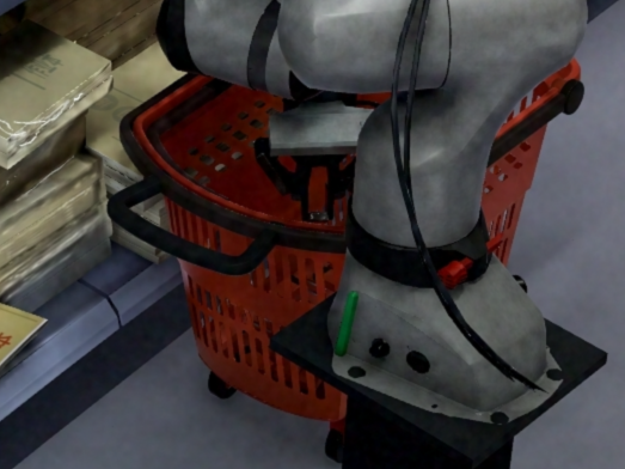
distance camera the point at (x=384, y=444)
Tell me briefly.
Maybe 2.48 meters.
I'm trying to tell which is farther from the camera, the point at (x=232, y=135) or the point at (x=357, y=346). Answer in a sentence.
It's the point at (x=232, y=135).
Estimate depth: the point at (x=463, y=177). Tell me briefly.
Close to 2.32 meters.
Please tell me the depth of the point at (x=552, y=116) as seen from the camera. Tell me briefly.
2.88 meters or so.
